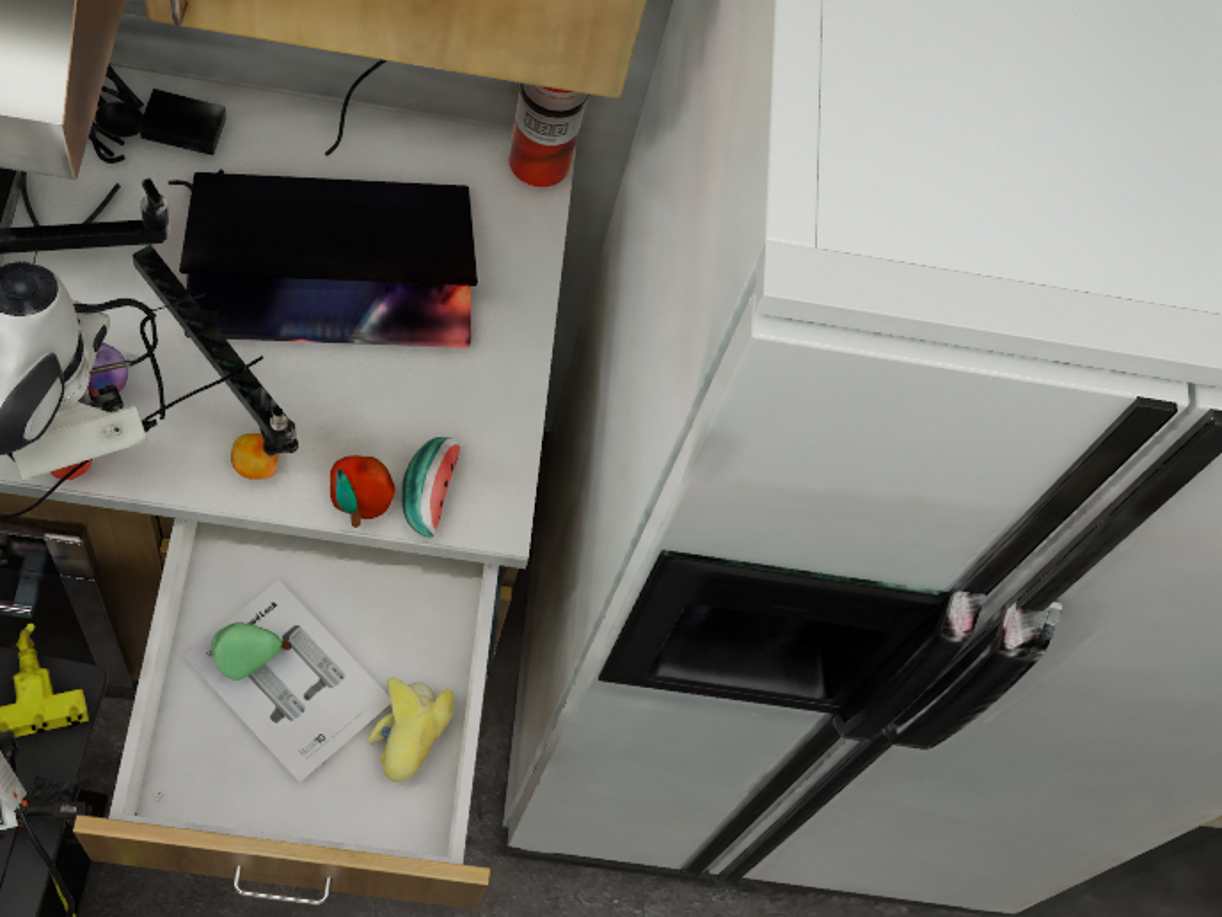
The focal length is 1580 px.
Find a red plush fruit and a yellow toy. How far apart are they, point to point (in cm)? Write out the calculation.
Red plush fruit: pixel (357, 484), depth ≈ 179.1 cm
Yellow toy: pixel (432, 718), depth ≈ 187.4 cm
Offset in the image plane ≈ 28.8 cm
Depth offset = 187.4 - 179.1 = 8.3 cm
Distance = √(offset in the image plane² + depth offset²) = √(28.8² + 8.3²) = 30.0 cm
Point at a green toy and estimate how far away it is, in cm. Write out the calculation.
Location: (240, 645)
Edges: (216, 664), (268, 630)
Apparent size = √((268 - 216)² + (664 - 630)²) = 62 px
True size ≈ 7.3 cm
Depth = focal length × true size / apparent size = 1580 × 7.3 / 62 = 186.0 cm
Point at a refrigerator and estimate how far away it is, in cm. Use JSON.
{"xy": [913, 514], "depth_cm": 130.3}
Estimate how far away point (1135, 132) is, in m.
1.17
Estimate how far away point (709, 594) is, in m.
1.49
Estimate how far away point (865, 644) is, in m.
1.60
